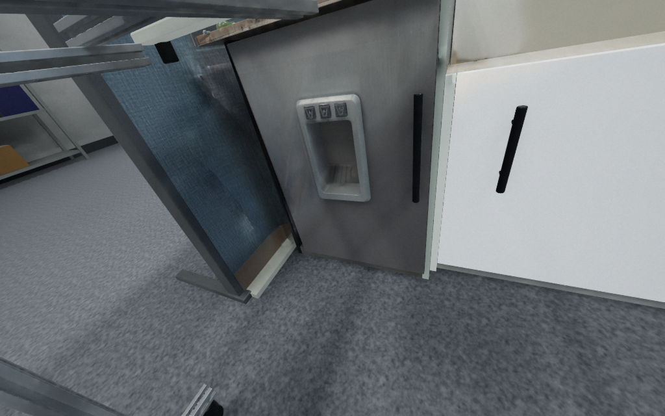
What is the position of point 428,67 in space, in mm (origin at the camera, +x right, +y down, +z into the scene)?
(124, -181, 297)

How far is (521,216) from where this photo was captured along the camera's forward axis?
39.8 cm

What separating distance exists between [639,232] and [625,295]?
0.15 meters

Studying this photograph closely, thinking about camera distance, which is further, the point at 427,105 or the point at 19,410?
the point at 427,105

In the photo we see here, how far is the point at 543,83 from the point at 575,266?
0.33 metres

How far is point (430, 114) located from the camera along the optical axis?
32.7 centimetres

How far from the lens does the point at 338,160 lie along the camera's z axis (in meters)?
0.47

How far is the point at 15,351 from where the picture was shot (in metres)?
0.58

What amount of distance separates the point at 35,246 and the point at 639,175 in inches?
75.82

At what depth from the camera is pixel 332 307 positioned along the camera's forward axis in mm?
524

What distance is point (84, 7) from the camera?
0.07 meters

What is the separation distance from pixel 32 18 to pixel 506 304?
85.6cm

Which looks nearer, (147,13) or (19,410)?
(147,13)

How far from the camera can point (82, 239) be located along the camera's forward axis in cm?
101.6

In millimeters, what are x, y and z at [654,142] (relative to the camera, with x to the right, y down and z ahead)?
(397, -81, 283)

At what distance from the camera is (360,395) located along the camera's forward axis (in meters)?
0.38

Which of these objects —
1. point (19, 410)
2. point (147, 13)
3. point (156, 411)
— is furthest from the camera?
point (156, 411)
